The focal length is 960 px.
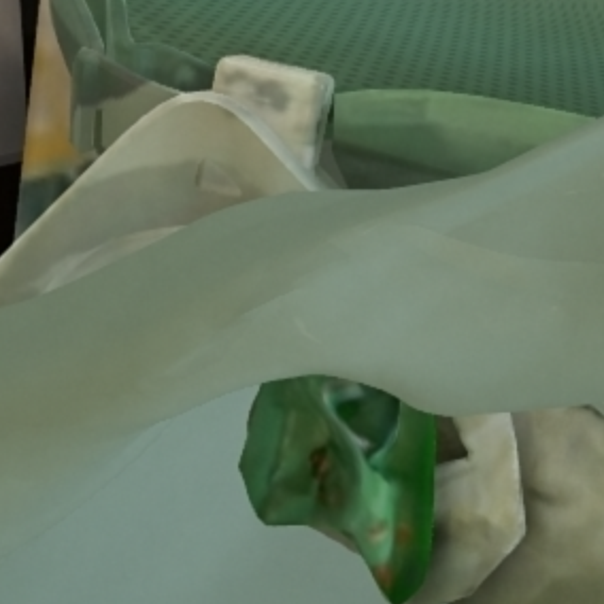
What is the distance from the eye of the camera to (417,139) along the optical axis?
128 mm

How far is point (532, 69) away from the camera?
183 mm

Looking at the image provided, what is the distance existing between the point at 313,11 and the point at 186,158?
71 millimetres

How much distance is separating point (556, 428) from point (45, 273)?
229 millimetres

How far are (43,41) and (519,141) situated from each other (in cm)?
28.0

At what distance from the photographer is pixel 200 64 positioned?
14.7cm

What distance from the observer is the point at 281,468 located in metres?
0.332

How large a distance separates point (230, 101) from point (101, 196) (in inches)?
0.90

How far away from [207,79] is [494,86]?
0.180 ft

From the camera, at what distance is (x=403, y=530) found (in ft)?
0.998

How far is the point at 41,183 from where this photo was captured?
0.381 m

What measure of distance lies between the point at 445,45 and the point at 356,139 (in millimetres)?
68

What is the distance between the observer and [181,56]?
149mm

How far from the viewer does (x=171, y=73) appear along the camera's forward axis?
0.493 ft

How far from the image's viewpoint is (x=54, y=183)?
1.247 ft

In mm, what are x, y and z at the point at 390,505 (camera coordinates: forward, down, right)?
(303, 63, 28)

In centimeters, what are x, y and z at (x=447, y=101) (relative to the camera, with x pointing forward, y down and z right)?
(12.9, -2.8, 2.0)

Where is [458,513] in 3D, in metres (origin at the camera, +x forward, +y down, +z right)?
(0.315, 0.069, 0.052)
